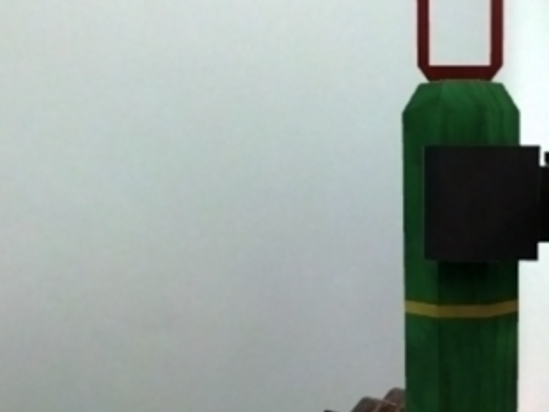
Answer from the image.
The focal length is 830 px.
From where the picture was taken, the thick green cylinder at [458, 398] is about 13.6 cm away.
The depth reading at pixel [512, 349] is 13.8 cm.
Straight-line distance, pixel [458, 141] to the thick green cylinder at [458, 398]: 4.3 cm.
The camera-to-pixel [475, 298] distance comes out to 13.4 cm.
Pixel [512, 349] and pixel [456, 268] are 1.8 cm apart.
